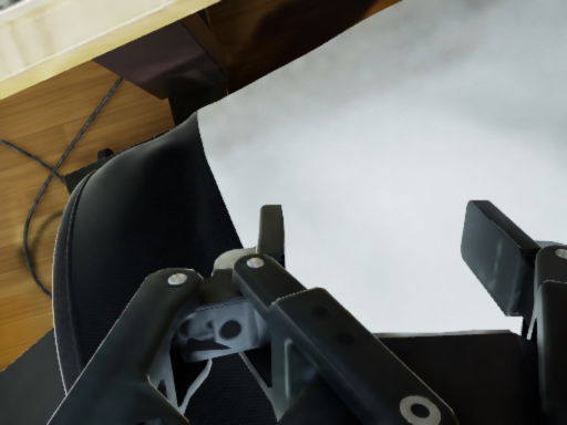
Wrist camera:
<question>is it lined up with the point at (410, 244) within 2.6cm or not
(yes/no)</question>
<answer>No</answer>
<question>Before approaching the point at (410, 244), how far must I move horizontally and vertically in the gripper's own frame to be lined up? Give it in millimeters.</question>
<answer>right by 40, then down by 50</answer>
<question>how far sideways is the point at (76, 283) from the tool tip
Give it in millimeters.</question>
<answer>left by 157</answer>
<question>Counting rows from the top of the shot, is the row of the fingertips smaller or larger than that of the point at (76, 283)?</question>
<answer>Smaller</answer>
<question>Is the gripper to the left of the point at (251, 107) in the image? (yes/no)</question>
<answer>No</answer>
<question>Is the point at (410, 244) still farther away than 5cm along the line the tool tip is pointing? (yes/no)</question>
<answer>Yes</answer>
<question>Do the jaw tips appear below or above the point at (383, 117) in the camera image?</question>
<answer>Below</answer>
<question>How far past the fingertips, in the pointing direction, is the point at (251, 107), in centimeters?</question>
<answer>17.0</answer>
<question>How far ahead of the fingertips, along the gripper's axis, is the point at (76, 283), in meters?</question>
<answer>0.106</answer>
